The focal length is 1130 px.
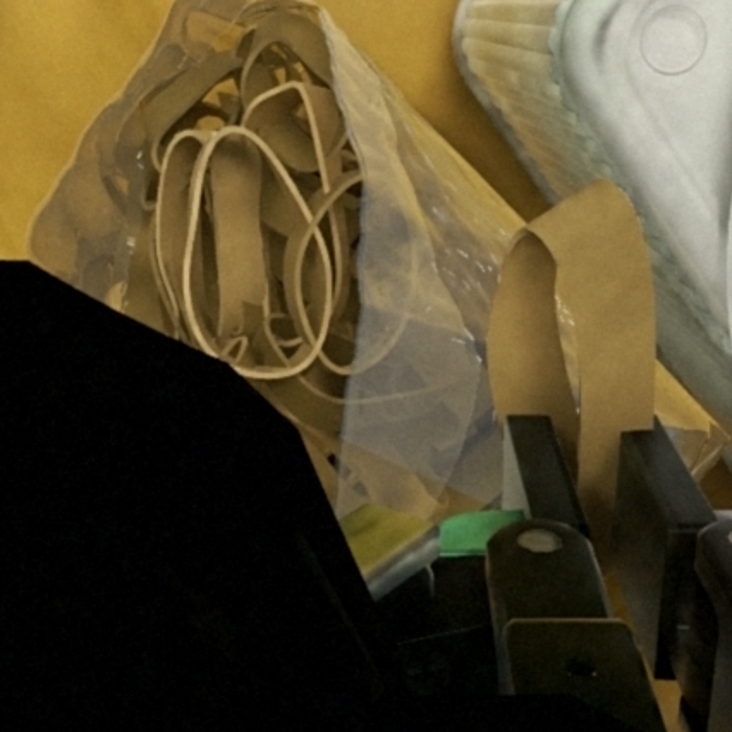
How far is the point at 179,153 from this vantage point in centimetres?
24.4

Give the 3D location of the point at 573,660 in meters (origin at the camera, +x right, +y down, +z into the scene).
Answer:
(0.018, 0.026, 0.098)

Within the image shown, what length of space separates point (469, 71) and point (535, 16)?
0.418 ft

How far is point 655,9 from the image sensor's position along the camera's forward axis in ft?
0.69

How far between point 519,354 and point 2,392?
6.04 inches

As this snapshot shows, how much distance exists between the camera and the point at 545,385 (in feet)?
0.56

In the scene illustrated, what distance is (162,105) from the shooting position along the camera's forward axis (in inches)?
10.10

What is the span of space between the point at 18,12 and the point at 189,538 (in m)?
0.39

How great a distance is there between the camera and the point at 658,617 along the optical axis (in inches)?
5.44

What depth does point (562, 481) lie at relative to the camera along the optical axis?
0.476 ft

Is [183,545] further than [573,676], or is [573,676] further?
[573,676]

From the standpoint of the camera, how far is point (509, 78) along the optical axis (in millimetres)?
283

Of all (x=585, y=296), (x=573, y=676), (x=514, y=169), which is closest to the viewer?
(x=573, y=676)

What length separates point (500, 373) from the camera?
17.1 centimetres

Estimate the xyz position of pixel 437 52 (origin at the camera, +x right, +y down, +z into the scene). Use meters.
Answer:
(0.023, -0.103, 0.371)

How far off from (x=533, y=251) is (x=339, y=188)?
0.07m

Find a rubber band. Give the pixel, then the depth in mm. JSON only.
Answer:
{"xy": [614, 363], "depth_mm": 157}

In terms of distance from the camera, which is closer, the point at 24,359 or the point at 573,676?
the point at 24,359
